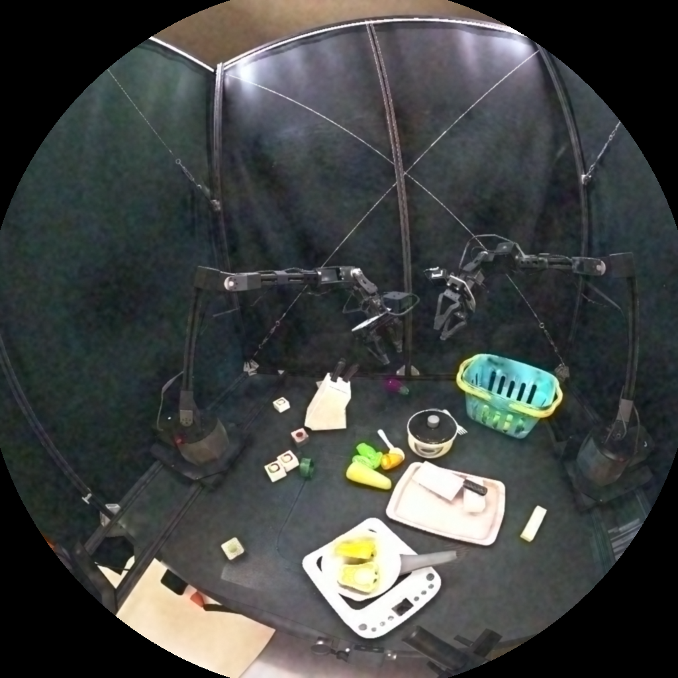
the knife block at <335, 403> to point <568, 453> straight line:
22.7in
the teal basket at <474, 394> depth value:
19.6in
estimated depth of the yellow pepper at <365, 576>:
8.8in
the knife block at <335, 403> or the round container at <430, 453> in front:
the round container
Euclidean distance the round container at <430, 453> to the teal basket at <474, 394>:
6.8in
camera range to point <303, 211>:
25.9in
